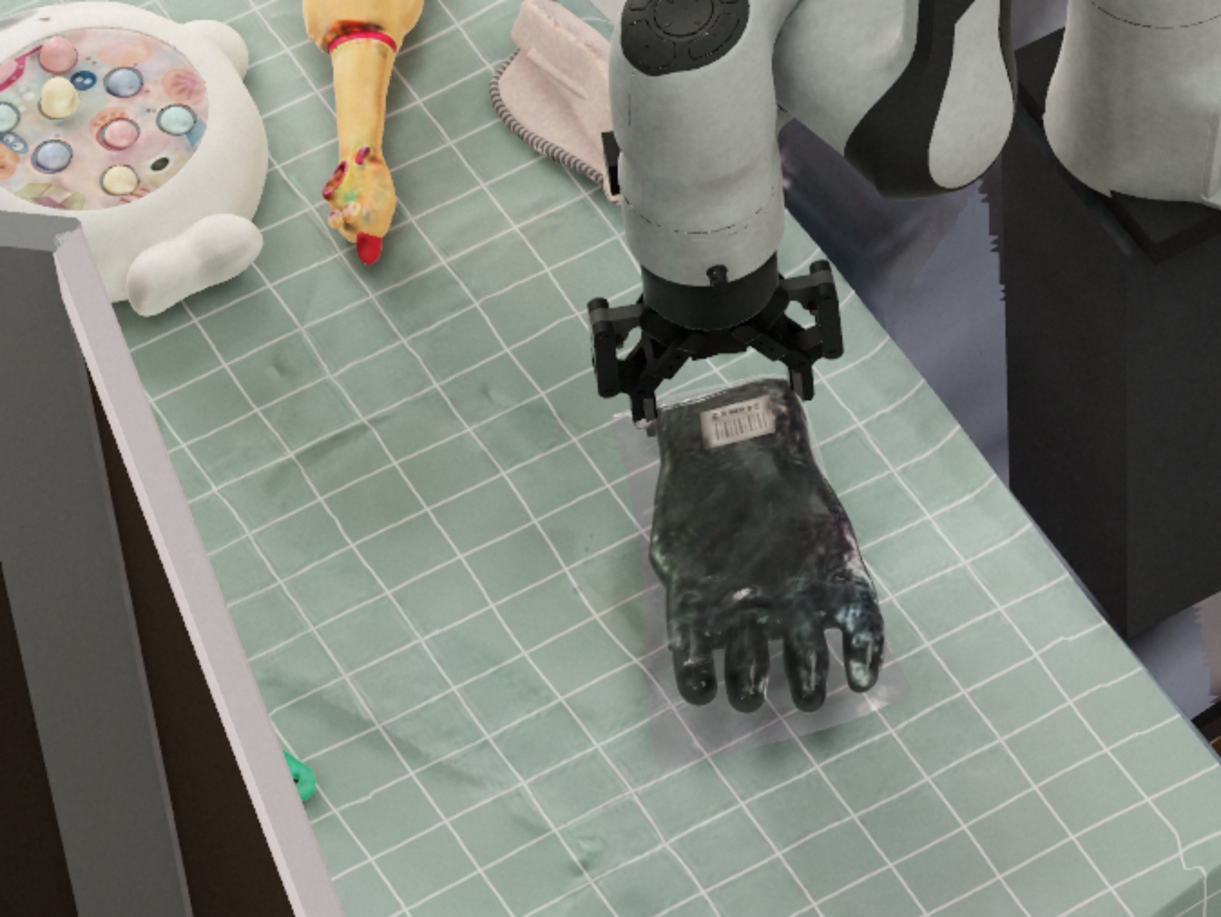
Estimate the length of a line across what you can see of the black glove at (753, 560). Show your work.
Physical span ≈ 12.0 cm
Opposite edges: (643, 588), (855, 535)
Span in pixels = √((855 − 643)² + (588 − 535)²) = 219 px
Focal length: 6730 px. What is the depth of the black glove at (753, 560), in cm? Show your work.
Distance from the camera = focal length × physical span / span in pixels = 6730 × 12.0 / 219 = 368.8 cm
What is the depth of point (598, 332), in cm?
369.8
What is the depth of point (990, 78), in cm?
354.6
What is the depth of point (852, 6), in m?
3.564
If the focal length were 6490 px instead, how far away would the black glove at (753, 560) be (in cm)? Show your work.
Distance from the camera = focal length × physical span / span in pixels = 6490 × 12.0 / 219 = 355.6 cm
